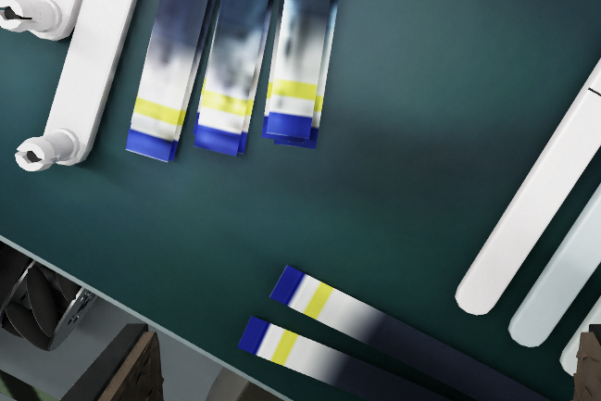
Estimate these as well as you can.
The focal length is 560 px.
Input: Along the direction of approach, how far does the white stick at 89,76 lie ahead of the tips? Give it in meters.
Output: 0.071 m.
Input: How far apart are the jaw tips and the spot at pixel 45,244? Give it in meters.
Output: 0.129 m.
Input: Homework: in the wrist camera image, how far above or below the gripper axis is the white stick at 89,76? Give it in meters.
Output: Up: 0.053 m.
